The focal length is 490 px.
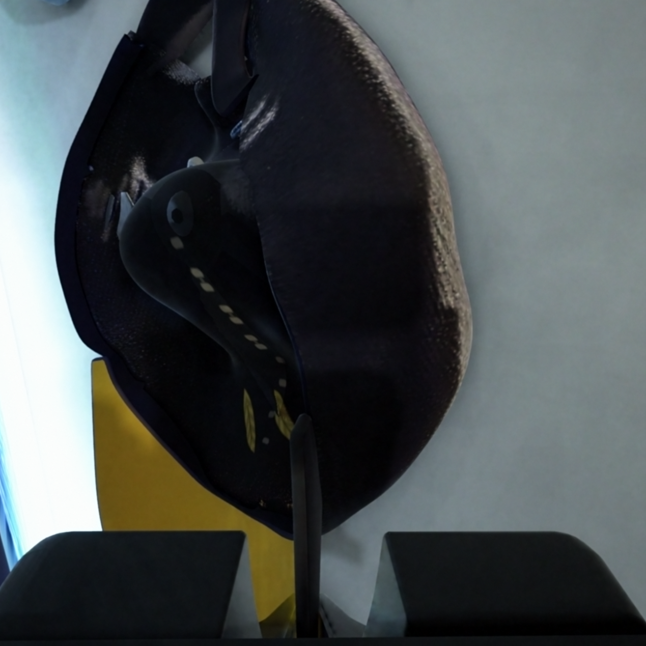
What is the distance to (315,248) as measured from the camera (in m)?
0.119

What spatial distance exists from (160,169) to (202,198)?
0.102 m

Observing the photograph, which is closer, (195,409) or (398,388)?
(398,388)

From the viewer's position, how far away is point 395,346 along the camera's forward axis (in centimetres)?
11.9

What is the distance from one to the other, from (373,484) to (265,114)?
0.109 metres

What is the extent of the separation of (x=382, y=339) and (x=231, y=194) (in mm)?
60

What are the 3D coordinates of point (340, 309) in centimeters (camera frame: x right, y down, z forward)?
(0.4, -0.3, 11.5)

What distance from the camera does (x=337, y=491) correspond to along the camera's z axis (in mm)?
129

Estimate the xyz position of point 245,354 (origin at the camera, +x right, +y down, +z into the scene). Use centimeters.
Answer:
(-3.0, 1.2, 18.8)

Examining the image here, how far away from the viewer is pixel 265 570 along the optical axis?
0.184 meters

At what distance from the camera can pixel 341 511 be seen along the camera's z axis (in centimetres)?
13.8

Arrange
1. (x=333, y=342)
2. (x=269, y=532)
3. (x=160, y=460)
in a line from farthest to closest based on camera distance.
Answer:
(x=160, y=460) → (x=269, y=532) → (x=333, y=342)

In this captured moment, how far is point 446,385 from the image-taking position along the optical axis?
0.423 ft

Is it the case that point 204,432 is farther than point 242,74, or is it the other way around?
point 204,432

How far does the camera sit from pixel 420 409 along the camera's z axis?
12.8 centimetres

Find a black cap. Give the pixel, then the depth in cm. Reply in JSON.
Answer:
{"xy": [339, 317], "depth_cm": 11.4}

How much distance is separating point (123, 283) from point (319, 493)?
0.161 m

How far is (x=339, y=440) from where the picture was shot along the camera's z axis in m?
0.120
